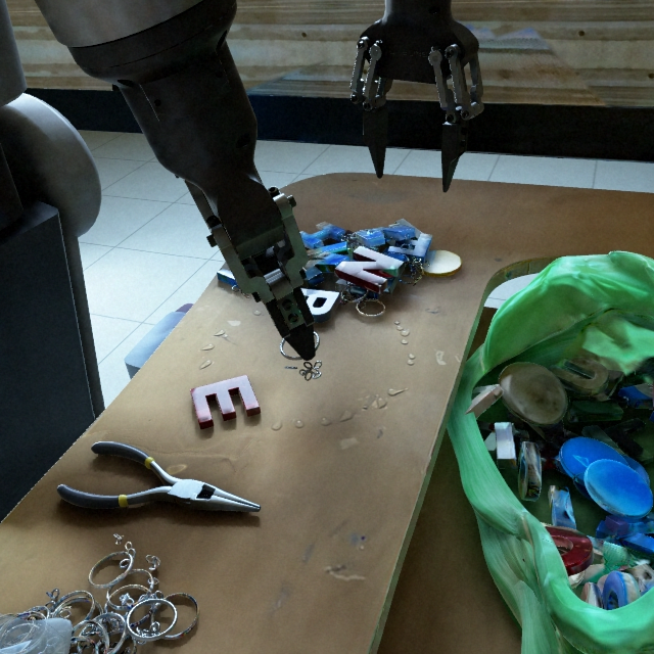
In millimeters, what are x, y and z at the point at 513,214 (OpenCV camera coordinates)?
(196, -119, 679)

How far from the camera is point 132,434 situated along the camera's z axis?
1.449 feet

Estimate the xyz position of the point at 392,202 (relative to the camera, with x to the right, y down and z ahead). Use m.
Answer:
(0.074, -0.139, 0.723)

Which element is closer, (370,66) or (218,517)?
(218,517)

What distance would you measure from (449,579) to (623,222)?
0.421m

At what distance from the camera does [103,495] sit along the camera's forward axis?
0.399 metres

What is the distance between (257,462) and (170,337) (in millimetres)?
168

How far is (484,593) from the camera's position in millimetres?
394

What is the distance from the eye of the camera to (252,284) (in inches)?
12.12

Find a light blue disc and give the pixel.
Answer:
(607, 484)

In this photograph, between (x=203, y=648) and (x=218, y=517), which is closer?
(x=203, y=648)

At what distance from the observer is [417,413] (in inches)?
17.29

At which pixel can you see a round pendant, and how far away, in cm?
[442,262], 59.6 cm

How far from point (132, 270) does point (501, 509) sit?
2004 mm

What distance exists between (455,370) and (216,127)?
27.4cm

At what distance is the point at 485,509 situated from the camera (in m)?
0.395

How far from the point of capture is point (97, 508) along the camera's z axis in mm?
386

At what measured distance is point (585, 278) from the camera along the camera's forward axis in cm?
48.6

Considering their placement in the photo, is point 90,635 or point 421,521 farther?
point 421,521
